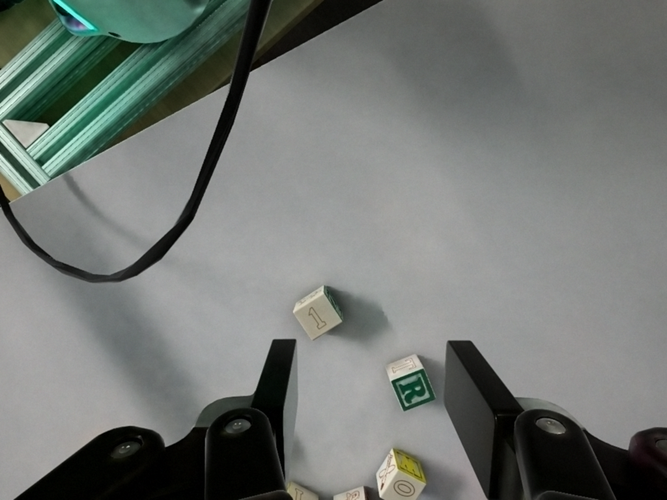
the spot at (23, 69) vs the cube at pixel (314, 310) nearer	The cube at pixel (314, 310)
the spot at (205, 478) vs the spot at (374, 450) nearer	The spot at (205, 478)
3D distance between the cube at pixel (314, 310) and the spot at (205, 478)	26.0 centimeters
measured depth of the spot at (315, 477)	37.4 centimeters
